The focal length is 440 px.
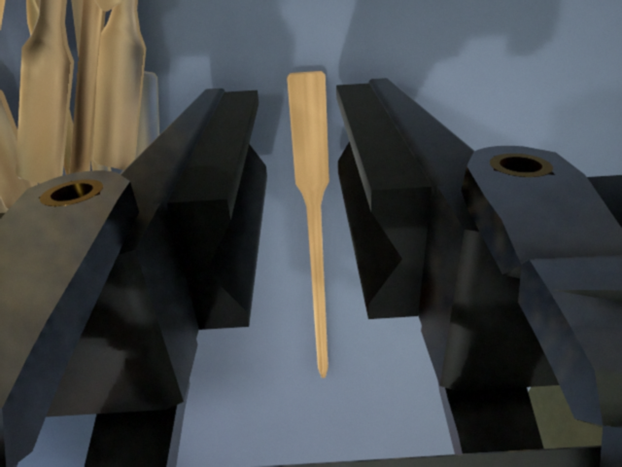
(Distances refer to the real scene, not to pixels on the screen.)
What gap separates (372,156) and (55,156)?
0.077 m

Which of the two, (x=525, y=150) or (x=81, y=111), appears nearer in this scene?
(x=525, y=150)

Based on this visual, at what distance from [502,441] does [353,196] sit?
5.1 cm

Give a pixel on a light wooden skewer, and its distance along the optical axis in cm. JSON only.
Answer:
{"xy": [312, 173], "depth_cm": 11.6}

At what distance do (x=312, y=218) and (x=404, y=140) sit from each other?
58 millimetres

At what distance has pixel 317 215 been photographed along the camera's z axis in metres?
0.122

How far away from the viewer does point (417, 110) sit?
7.8 cm

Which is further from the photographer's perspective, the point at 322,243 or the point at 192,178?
the point at 322,243

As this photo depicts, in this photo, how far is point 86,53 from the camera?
0.095 m

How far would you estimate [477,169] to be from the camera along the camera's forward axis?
0.045 m

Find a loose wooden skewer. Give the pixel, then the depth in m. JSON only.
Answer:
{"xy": [43, 108], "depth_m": 0.095}

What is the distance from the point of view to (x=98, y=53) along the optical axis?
9.5 cm

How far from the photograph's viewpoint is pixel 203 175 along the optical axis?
6.1 centimetres

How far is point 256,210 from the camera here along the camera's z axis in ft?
0.288

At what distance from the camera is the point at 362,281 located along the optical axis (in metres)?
0.071

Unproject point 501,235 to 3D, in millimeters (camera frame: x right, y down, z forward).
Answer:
(16, 0, 36)

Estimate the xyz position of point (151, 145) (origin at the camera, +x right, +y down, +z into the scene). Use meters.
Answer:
(-0.025, -0.014, 0.069)

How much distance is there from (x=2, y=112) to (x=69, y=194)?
7.4 centimetres

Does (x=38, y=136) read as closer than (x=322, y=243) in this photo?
Yes
